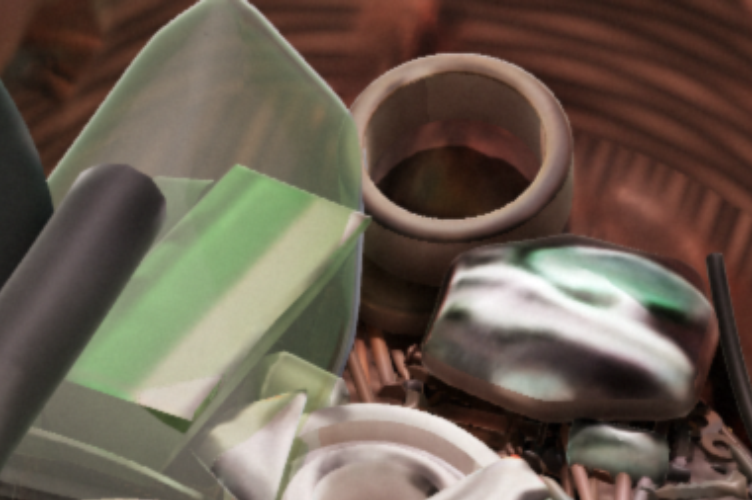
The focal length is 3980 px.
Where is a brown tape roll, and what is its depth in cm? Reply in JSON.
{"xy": [547, 121], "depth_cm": 72.3}
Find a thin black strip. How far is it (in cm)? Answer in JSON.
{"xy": [743, 390], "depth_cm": 71.4}
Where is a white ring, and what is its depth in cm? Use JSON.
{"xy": [351, 467], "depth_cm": 67.4}
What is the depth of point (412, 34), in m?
0.752
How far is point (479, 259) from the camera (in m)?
0.707
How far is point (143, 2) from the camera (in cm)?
73.3
